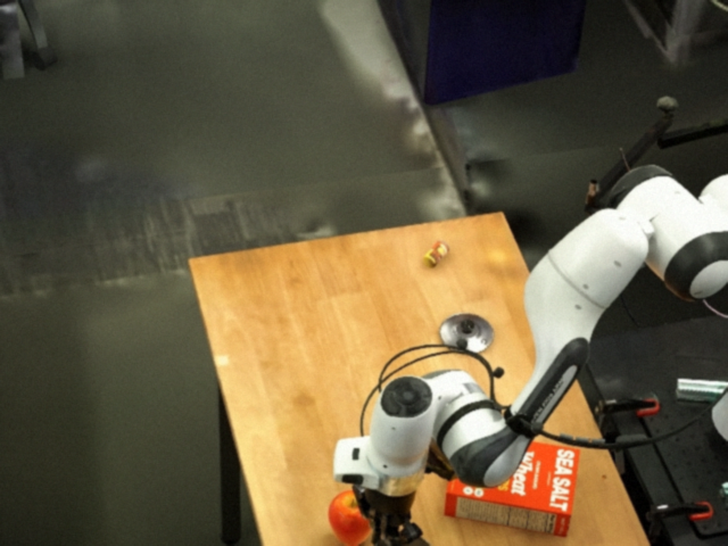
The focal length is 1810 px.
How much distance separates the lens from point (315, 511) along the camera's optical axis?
2.866m

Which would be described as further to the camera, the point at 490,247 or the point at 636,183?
the point at 490,247

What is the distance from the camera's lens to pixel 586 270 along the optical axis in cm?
242.1

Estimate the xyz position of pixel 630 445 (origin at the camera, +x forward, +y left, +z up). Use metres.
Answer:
(2.400, -0.354, -0.229)

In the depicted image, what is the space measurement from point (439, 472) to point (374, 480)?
0.111m

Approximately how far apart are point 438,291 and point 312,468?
1.509 ft

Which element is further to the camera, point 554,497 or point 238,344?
point 238,344

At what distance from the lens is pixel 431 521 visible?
9.387ft

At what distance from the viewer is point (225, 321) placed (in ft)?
10.326

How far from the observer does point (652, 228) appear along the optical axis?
2.455 metres

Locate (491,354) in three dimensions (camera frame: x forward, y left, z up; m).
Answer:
(3.118, -0.221, -0.140)

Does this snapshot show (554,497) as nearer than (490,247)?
Yes

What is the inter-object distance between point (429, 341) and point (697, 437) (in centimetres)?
48.6

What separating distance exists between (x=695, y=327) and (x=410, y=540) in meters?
0.821

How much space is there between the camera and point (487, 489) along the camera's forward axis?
283.6 cm

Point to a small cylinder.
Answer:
[433, 259]

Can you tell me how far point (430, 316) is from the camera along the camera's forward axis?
3.175m

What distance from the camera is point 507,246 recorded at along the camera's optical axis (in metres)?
3.307
